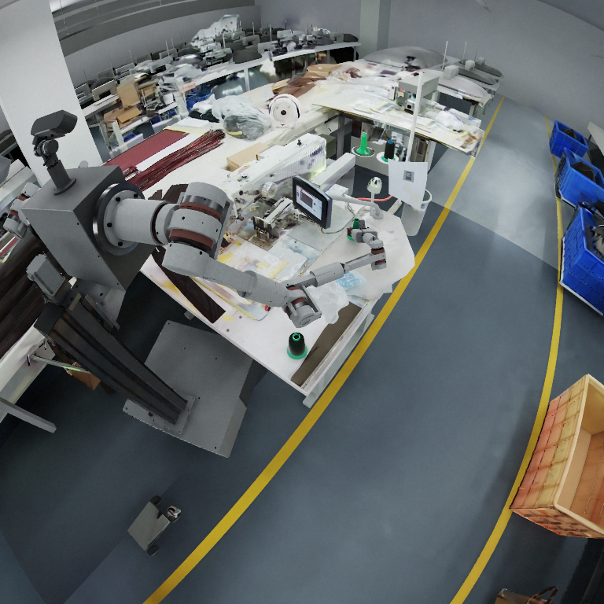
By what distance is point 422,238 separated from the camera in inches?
96.99

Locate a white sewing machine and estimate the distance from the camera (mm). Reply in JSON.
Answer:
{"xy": [257, 181], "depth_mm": 1194}

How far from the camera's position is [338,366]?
179.0 centimetres

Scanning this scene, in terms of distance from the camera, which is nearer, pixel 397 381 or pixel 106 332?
pixel 106 332

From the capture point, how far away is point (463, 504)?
1.295 meters

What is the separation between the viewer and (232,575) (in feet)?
3.698

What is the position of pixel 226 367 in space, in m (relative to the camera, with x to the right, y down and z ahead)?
(-0.367, 0.318, 1.434)

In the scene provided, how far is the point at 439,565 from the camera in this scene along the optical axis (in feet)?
3.625

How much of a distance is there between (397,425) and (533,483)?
91.0 cm

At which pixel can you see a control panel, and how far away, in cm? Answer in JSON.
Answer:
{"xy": [301, 198], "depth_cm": 113.6}

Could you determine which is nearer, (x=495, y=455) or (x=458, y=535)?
(x=458, y=535)

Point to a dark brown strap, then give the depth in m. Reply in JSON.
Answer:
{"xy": [219, 313], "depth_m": 1.113}

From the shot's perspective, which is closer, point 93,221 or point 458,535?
point 93,221

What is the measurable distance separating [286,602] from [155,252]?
1893 millimetres

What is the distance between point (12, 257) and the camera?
1096mm

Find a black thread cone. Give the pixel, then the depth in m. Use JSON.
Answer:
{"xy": [300, 348], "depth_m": 0.963}

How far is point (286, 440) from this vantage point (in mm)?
1580

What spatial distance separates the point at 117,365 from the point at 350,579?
1.507 metres

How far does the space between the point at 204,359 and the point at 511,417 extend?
1889 millimetres

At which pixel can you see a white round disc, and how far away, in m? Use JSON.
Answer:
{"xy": [288, 113], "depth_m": 2.103}

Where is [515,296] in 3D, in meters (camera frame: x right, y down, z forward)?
(1.750, -0.048, 2.099)

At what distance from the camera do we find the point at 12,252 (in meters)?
1.125
